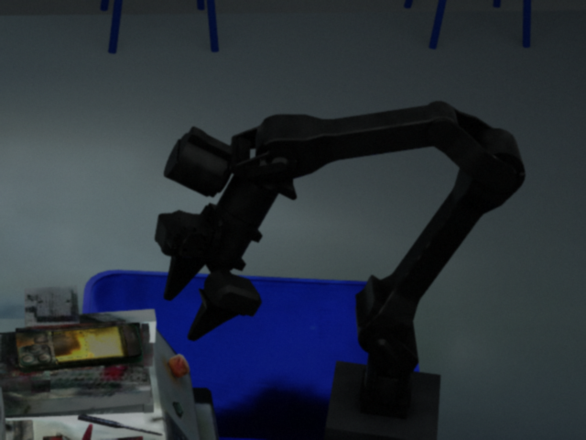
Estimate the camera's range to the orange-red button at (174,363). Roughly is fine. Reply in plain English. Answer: Seen from the camera, the orange-red button at (174,363) lies at a depth of 202 centimetres.
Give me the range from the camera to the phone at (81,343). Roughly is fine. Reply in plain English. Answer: The range from the camera to the phone at (81,343) is 185 centimetres.
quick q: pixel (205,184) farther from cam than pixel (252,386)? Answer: No
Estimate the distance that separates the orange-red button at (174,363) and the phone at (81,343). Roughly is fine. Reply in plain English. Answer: Straight-line distance, the orange-red button at (174,363) to the phone at (81,343): 20 centimetres.
